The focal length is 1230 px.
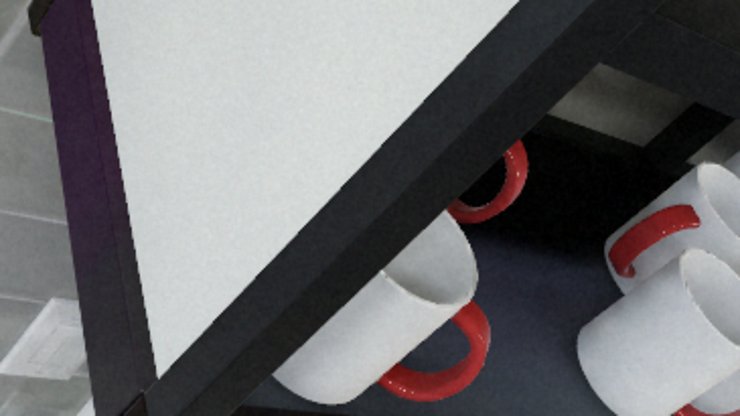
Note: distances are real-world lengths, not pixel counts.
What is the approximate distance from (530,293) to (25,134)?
364mm

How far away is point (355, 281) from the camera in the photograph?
0.48 metres

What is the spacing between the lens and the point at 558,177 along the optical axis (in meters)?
0.95

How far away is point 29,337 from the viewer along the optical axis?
3.447ft

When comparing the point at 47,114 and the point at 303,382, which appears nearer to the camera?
the point at 303,382

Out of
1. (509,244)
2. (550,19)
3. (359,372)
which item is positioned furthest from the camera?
(509,244)

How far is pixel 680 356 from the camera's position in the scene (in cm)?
76.1

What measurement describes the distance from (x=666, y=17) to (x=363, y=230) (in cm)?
13.4

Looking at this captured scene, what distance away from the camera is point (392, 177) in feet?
1.48

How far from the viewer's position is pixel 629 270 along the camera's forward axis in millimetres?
884

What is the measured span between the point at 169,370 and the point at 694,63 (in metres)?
0.27

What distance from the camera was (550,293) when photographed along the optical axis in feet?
2.76

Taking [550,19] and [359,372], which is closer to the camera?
[550,19]

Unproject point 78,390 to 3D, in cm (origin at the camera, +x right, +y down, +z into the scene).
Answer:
(-27.4, 17.1, 115.7)

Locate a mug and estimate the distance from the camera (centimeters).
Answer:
[657,358], 76.8 centimeters

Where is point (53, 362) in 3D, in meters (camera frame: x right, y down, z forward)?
(-0.279, 0.136, 1.090)

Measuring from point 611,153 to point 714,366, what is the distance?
0.981ft

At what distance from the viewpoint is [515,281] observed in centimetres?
82.3
